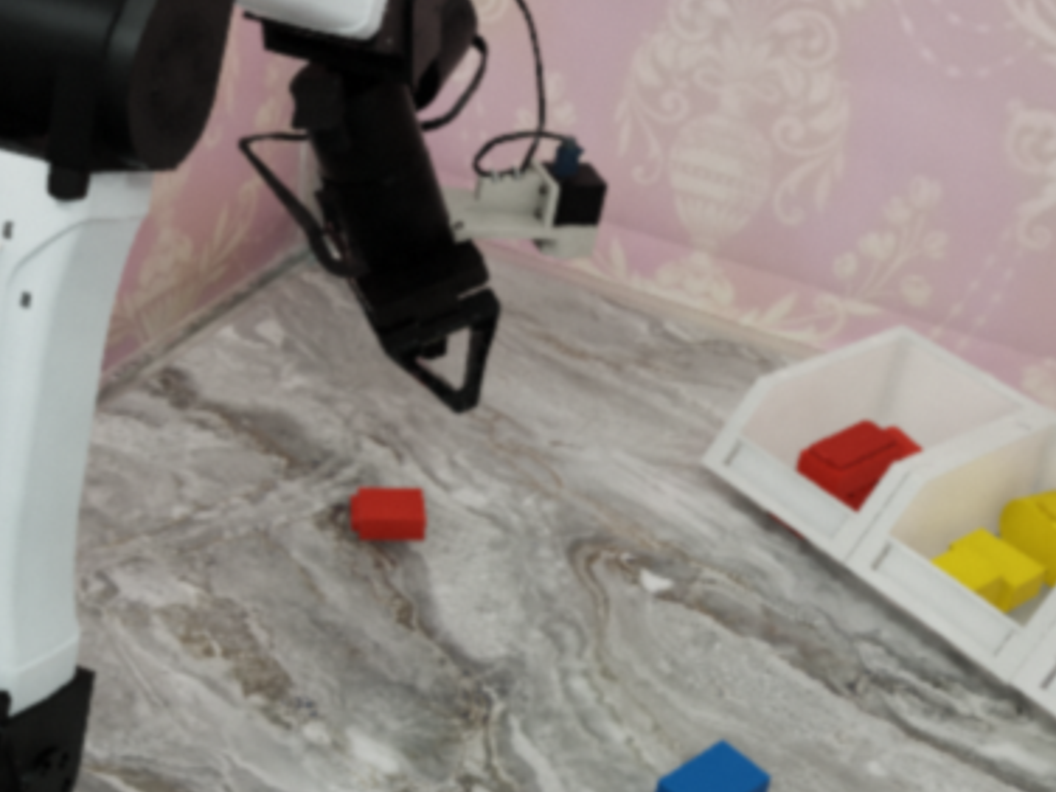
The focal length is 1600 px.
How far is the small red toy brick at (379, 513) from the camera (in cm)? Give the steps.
Real size ≈ 4.4 cm
Edges: (351, 512), (426, 515)
Apparent size = √((426 - 351)² + (515 - 512)²) = 75 px
Depth = focal length × real size / apparent size = 1600 × 4.4 / 75 = 93.9 cm
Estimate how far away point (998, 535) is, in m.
1.014
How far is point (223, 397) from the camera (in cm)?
105.4
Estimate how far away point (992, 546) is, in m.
0.960
